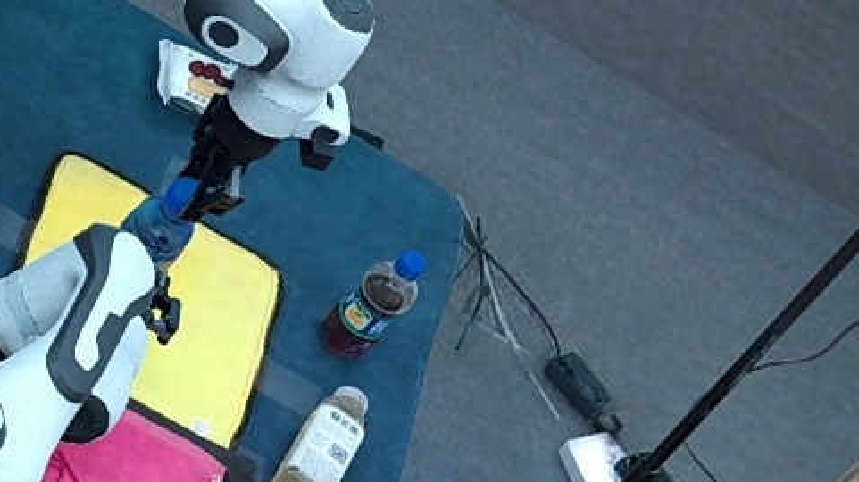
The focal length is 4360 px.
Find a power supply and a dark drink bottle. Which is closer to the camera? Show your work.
Power supply: at (570, 381), depth ≈ 612.8 cm
Dark drink bottle: at (358, 332), depth ≈ 477.4 cm
Compare the depths: 477.4 < 612.8
Closer: dark drink bottle
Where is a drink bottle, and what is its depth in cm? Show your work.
Location: (302, 472)
Opposite edges: (292, 444), (342, 473)
Span in the image = √((342 - 292)² + (473 - 444)²) = 58 px
Real span ≈ 6.5 cm
Depth = focal length × real span / span in the image = 4360 × 6.5 / 58 = 488.6 cm
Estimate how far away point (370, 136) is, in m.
6.184
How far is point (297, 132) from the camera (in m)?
4.373
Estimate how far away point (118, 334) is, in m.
4.227
